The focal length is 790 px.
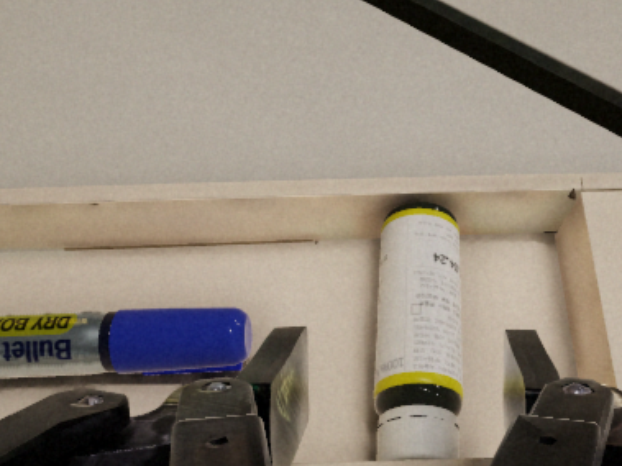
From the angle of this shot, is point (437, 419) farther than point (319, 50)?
No

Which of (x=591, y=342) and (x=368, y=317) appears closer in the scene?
(x=591, y=342)

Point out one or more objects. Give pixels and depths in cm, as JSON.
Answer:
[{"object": "small white cylinder", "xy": [411, 351], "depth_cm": 20.9}]

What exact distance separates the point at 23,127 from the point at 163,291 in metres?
0.098

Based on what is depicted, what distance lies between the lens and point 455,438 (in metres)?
0.201

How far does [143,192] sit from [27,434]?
0.447 ft

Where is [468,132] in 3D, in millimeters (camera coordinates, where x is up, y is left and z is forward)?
(37, -57, 285)

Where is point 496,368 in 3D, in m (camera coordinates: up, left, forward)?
(-0.040, -0.054, 0.229)

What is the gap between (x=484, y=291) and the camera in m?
0.244

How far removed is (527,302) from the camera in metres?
0.240

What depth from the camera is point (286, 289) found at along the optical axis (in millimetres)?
254

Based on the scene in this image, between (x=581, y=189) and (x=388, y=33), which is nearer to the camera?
(x=581, y=189)

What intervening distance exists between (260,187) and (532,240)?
89 mm

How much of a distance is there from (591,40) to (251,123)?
0.456 feet

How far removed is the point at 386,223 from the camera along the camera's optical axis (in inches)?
9.43

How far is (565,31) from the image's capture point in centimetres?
31.0

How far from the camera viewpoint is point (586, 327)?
0.218 metres

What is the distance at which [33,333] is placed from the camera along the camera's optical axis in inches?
9.23
